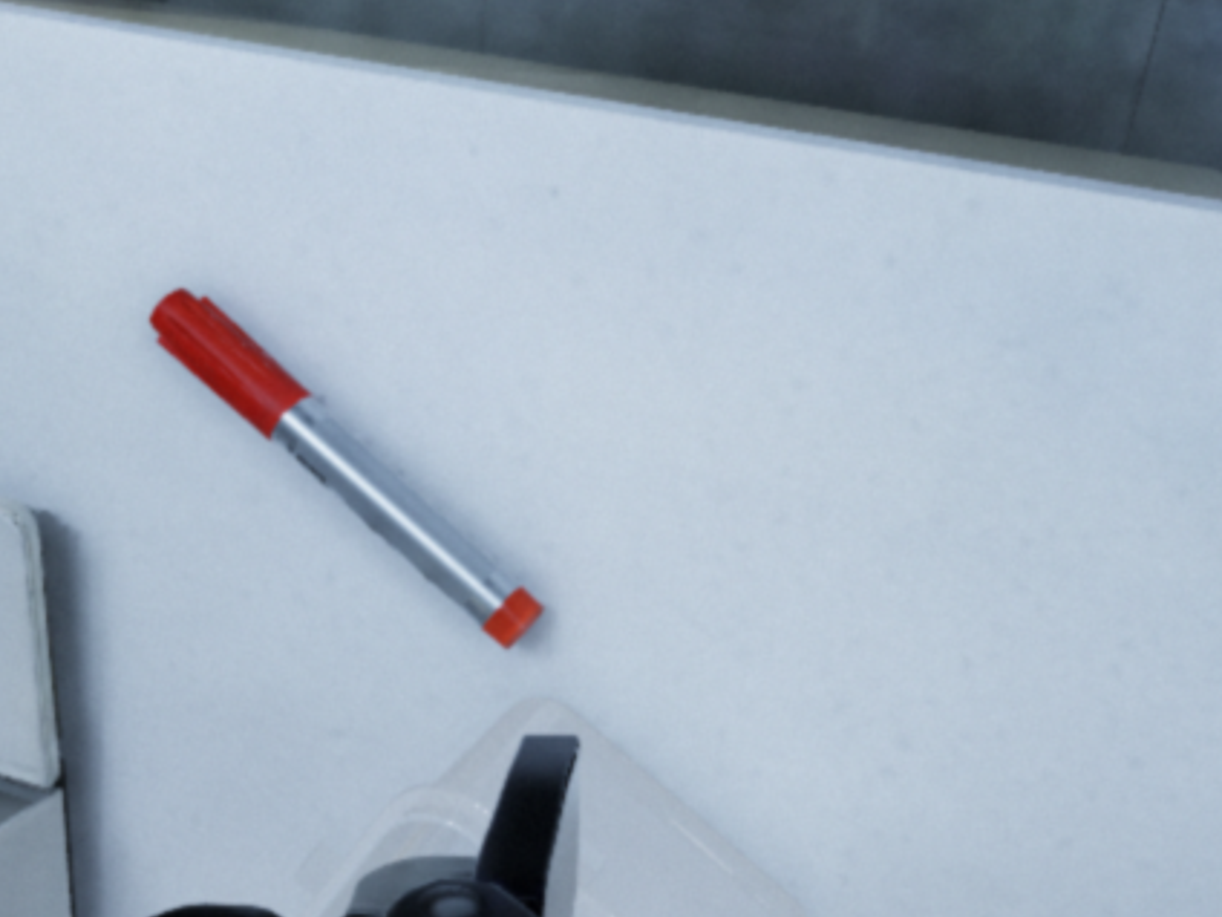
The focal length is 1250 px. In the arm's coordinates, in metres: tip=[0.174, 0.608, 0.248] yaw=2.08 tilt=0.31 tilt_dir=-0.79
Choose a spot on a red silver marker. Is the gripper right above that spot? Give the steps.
Red silver marker: at (422, 520)
Spot straight below the gripper: (985, 471)
Error right in the image ≈ -0.149 m
Error up in the image ≈ -0.030 m
Image right, in the arm's axes = (cos(yaw), sin(yaw)) = (cos(2.08), sin(2.08)) = (-0.487, 0.873)
Image up, in the arm's axes = (-sin(yaw), cos(yaw)) = (-0.873, -0.487)
Move = error right × image right + error up × image up = -0.149 × (-0.487, 0.873) + (-0.030) × (-0.873, -0.487) = (0.099, -0.115) m
New position = tip + move = (0.174, 0.608) + (0.099, -0.115) = (0.273, 0.493) m
Distance to move = √(0.099² + (-0.115)²) = 0.152 m
Lined up (within 0.02 m)? 0.152 ≥ 0.02, so no
